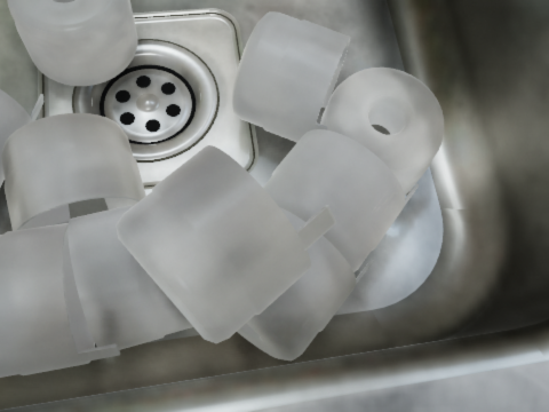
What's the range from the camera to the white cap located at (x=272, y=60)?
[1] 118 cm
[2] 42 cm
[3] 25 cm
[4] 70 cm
[3] 25 cm
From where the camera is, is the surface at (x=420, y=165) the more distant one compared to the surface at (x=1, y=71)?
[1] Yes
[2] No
[2] No
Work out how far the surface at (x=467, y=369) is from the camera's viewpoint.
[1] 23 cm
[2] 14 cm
[2] 14 cm
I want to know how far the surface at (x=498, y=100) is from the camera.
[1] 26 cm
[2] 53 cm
[1] 26 cm
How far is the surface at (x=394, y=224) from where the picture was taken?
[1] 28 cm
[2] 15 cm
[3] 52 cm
[1] 28 cm
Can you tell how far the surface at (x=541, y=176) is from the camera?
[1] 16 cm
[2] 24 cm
[2] 24 cm
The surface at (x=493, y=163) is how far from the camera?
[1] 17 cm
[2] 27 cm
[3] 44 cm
[2] 27 cm
